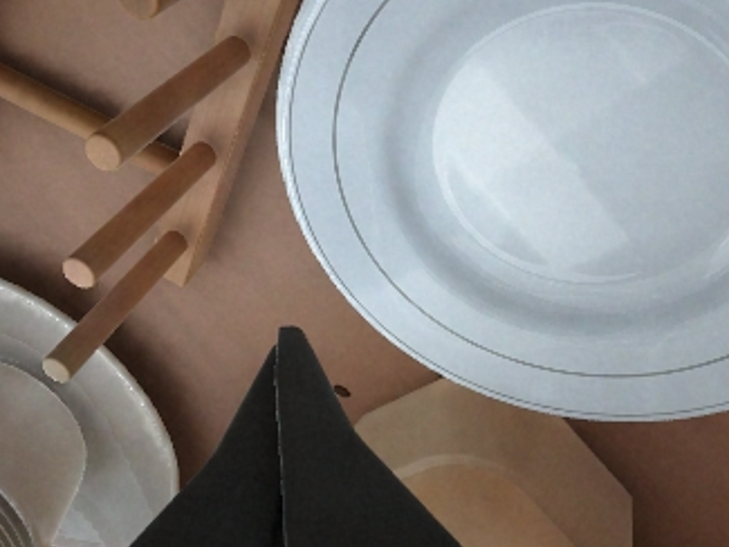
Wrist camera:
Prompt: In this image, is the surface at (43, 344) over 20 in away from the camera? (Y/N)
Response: N.

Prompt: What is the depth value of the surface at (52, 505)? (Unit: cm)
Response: 32.5

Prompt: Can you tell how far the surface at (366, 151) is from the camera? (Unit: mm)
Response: 189

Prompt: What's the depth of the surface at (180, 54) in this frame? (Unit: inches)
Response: 9.7

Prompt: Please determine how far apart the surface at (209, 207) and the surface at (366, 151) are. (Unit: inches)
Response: 3.3

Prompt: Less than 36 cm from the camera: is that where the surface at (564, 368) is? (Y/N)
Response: Y.

